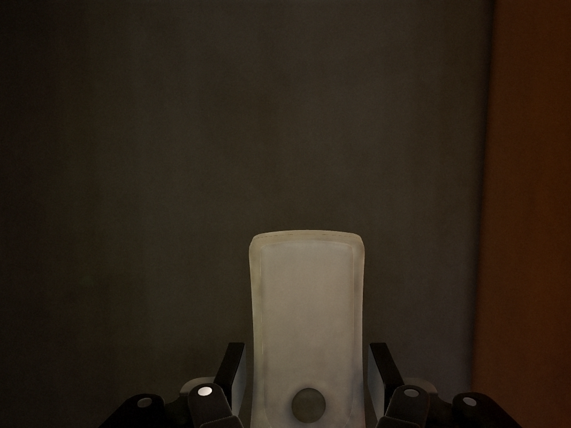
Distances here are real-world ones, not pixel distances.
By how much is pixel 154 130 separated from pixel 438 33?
18.9 cm

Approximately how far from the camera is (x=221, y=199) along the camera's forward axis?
284 millimetres

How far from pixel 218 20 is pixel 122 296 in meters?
0.191

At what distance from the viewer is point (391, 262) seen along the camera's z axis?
29.0 cm

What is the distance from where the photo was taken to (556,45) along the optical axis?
200 mm

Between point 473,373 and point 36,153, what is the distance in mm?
330

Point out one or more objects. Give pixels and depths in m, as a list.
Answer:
- white remote (328, 360): 0.167 m

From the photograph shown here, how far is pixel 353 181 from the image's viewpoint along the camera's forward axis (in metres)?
0.281

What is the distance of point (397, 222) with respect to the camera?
0.936ft

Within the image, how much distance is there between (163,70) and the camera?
27.1 centimetres

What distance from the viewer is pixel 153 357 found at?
30.3 cm

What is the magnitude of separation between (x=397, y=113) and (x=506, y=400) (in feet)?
0.616

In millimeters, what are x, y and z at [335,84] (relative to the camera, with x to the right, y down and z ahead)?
(32, -82, 271)

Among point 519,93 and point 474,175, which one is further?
point 474,175

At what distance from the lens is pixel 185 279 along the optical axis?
0.293 m

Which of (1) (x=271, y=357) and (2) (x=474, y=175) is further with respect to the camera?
(2) (x=474, y=175)

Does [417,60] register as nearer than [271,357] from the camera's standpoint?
No

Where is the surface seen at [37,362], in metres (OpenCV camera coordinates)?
(-0.172, 0.103, 0.304)
